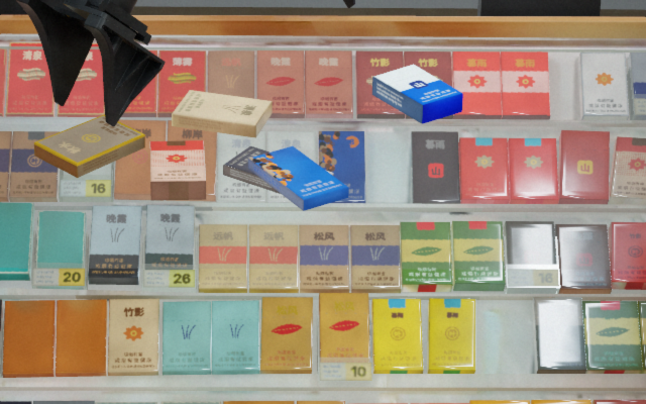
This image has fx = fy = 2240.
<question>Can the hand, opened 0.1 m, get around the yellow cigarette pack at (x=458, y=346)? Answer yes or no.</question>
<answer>Yes</answer>
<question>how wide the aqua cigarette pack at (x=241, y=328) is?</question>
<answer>Around 0.05 m, I'd say.</answer>
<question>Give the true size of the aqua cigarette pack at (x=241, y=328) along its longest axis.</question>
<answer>0.08 m end to end.</answer>
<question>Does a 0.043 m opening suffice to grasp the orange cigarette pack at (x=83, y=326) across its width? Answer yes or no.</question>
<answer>No</answer>
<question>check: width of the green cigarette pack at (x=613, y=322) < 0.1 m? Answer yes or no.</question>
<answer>Yes</answer>
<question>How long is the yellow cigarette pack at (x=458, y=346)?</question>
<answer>I'd put the yellow cigarette pack at (x=458, y=346) at 0.08 m.</answer>
